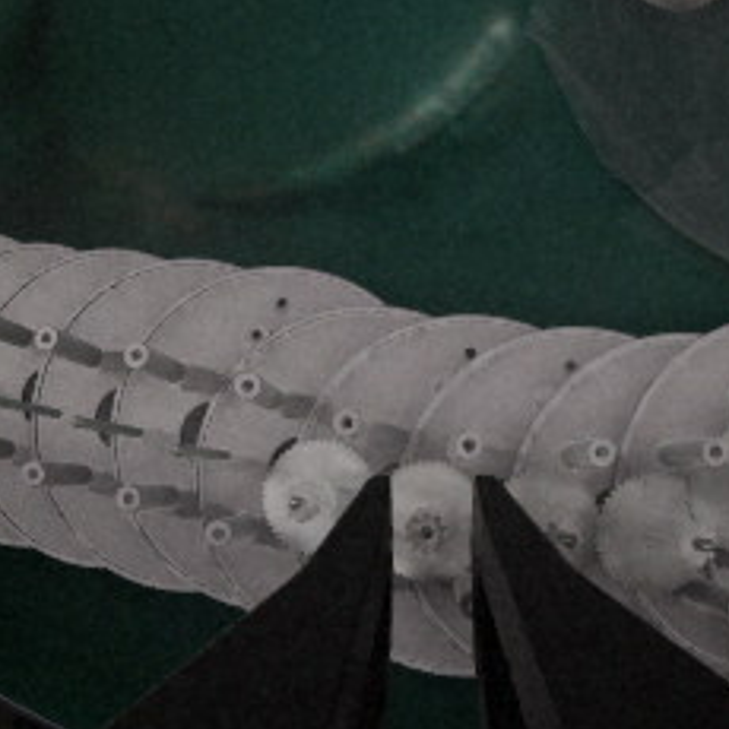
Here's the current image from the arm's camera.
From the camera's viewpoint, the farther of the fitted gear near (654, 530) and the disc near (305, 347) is the disc.
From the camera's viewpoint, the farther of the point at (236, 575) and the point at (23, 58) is the point at (23, 58).
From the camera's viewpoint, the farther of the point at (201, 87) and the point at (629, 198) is the point at (201, 87).
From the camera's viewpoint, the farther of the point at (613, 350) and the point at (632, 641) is the point at (613, 350).
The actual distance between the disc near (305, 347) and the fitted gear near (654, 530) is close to 71 mm.
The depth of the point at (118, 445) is 157 mm.
